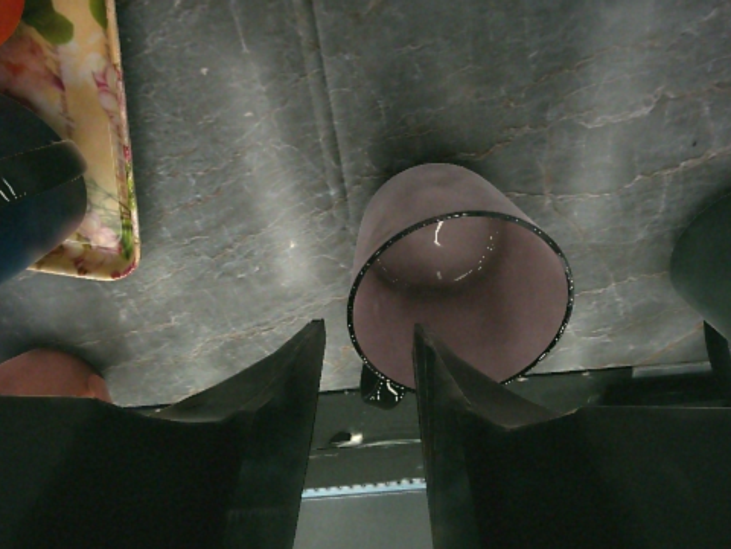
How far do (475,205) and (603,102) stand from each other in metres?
0.12

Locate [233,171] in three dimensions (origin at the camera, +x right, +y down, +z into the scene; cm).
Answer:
(-7.1, -5.6, 21.0)

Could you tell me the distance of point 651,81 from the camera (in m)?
0.18

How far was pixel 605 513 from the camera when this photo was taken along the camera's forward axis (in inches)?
1.14

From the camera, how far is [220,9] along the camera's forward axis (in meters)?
0.17

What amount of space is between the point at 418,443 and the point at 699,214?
25.3 cm

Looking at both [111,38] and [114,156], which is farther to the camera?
[114,156]

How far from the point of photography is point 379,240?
0.14 metres

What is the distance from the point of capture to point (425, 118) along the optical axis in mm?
194

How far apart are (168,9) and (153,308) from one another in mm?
171

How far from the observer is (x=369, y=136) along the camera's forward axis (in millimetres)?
199

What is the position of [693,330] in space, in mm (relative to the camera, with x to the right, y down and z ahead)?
(232, 39, 257)

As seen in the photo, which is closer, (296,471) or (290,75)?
(296,471)

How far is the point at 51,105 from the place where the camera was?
0.631 ft

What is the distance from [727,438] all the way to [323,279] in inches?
8.65

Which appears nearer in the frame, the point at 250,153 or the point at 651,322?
the point at 250,153

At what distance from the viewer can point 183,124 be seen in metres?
0.20
